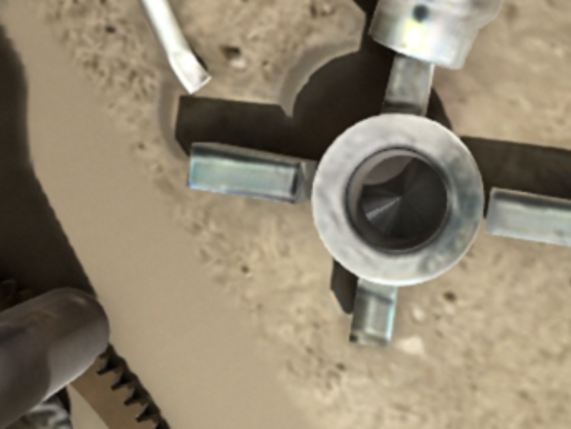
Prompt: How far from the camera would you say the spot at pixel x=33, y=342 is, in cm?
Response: around 45.8 centimetres

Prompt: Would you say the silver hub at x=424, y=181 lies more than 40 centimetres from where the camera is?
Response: yes

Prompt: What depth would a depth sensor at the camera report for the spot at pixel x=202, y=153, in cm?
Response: around 51.1 centimetres

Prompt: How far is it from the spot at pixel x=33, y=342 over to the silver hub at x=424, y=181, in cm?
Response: around 18.6 centimetres

